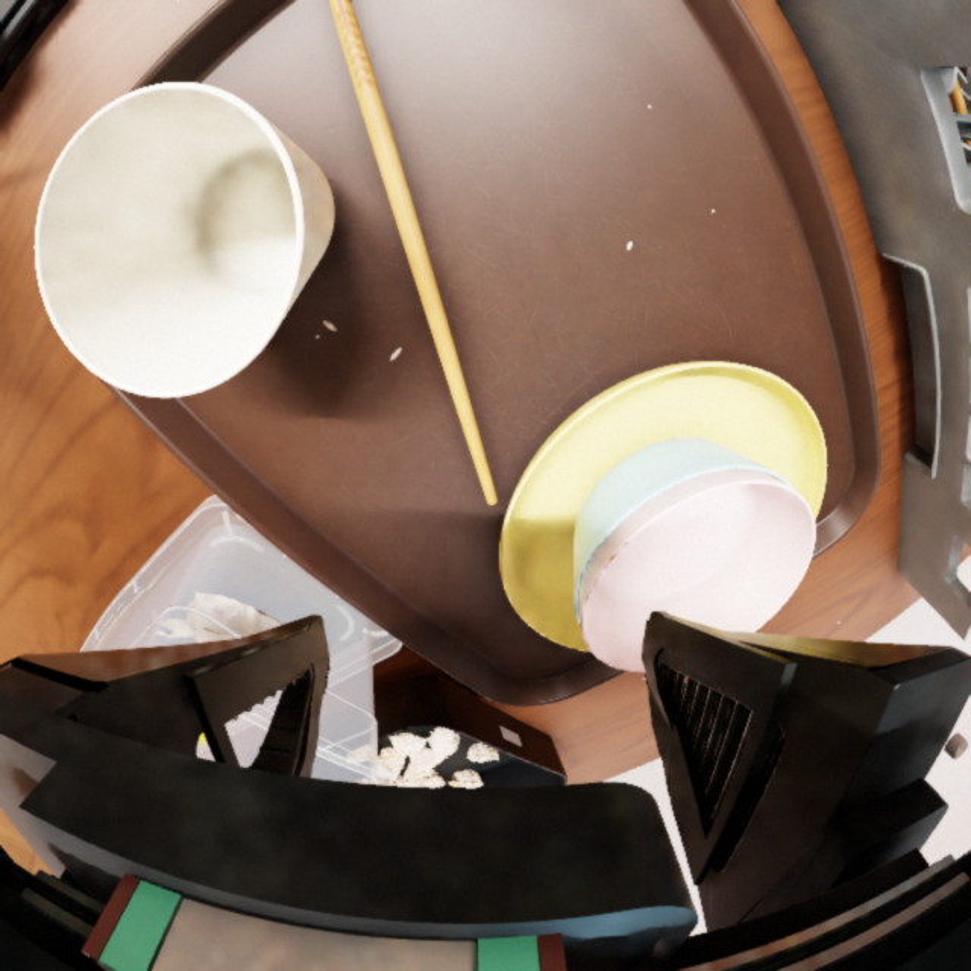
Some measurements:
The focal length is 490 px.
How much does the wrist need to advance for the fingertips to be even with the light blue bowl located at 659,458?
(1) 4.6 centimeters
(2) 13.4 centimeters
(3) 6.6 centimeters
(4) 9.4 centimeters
(4) 9.4 centimeters
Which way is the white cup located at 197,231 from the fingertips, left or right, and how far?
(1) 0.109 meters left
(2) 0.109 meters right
(1) 0.109 meters left
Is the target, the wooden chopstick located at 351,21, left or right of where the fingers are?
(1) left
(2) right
(1) left
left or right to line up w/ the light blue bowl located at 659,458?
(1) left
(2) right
(2) right
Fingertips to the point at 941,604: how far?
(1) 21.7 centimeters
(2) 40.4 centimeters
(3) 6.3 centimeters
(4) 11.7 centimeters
(2) 40.4 centimeters
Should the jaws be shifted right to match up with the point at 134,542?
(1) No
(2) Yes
(1) No
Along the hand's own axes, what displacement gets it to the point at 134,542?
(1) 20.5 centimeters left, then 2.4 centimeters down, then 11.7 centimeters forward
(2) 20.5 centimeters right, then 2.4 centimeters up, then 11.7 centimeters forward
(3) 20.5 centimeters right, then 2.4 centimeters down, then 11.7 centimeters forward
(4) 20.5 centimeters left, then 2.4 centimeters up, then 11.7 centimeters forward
(1) 20.5 centimeters left, then 2.4 centimeters down, then 11.7 centimeters forward
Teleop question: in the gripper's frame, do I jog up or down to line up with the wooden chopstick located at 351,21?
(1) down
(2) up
(2) up
